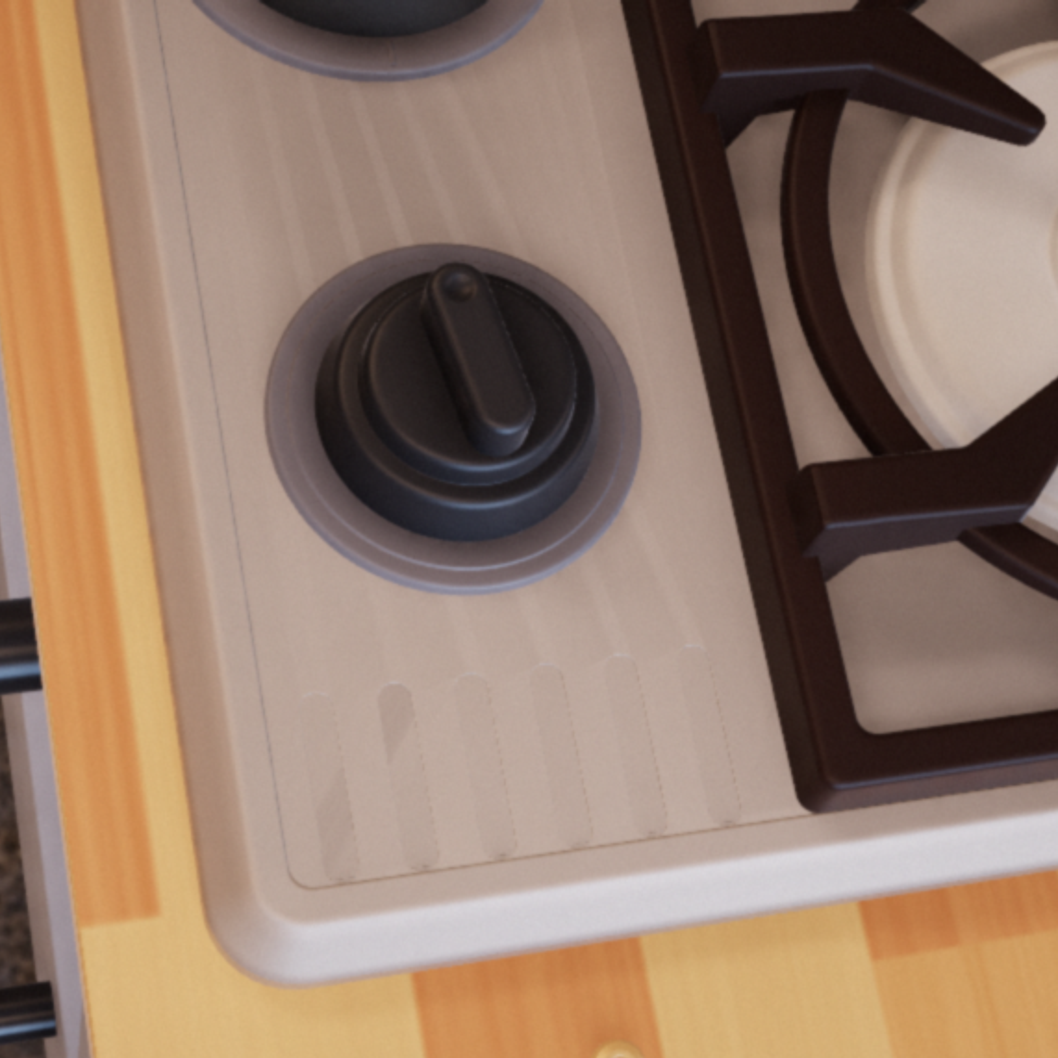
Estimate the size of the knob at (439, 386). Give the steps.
Physical span ≈ 3.6 cm
Endpoints: (360, 307), (560, 507)
Span in the image = √((560 − 360)² + (507 − 307)²) = 283 px
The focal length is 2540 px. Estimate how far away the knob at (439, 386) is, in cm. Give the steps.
Depth = focal length × physical span / span in the image = 2540 × 3.6 / 283 = 32.3 cm
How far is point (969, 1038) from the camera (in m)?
0.330
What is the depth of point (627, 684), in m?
0.324
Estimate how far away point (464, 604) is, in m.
0.322
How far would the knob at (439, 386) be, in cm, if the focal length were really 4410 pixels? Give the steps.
Depth = focal length × physical span / span in the image = 4410 × 3.6 / 283 = 56.1 cm
